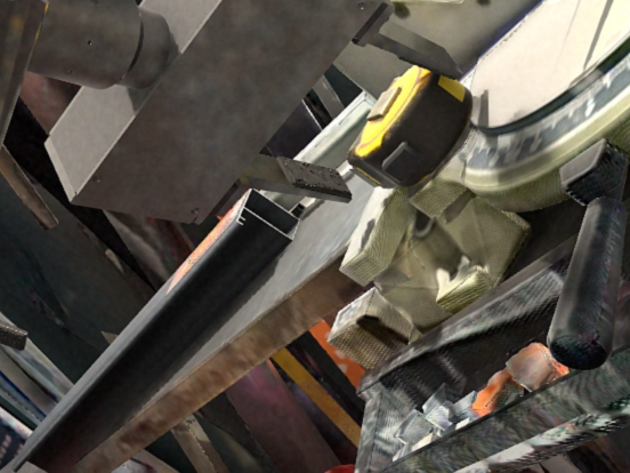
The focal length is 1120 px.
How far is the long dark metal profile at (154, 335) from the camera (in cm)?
97.1
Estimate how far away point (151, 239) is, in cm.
116.7
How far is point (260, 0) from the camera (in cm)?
50.1
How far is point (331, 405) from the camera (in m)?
1.367
